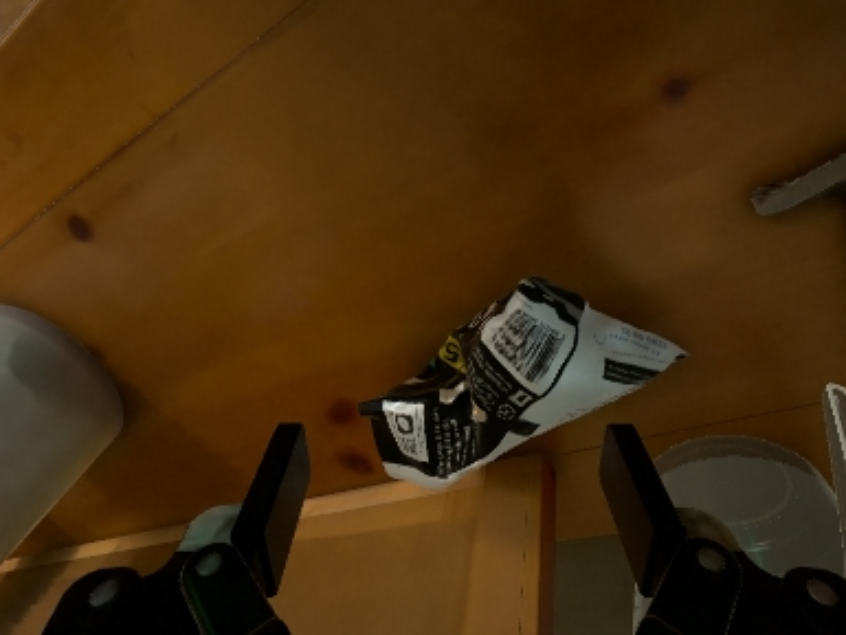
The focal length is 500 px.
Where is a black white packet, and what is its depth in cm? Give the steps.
Position in the image: (587, 363)
Endpoints: (483, 307), (546, 430)
Size in the image = √((546 − 483)² + (430 − 307)²) = 138 px
Actual size ≈ 6.7 cm
Distance = focal length × actual size / size in the image = 500 × 6.7 / 138 = 24.3 cm
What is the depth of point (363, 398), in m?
0.363
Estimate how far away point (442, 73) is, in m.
0.241
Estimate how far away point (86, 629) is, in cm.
9.0
